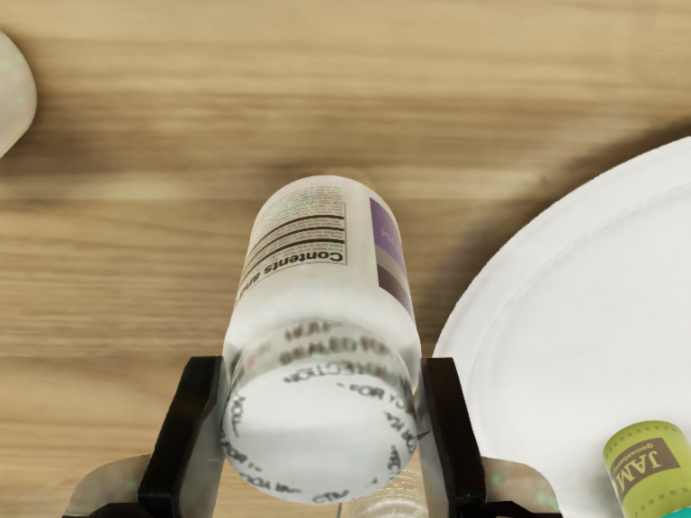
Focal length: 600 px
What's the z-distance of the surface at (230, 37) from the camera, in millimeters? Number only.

188

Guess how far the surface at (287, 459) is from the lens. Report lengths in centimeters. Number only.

12.3

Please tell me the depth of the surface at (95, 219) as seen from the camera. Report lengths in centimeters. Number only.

22.1

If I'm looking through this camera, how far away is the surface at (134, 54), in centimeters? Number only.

19.1

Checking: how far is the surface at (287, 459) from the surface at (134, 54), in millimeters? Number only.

137

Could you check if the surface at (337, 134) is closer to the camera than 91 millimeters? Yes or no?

No

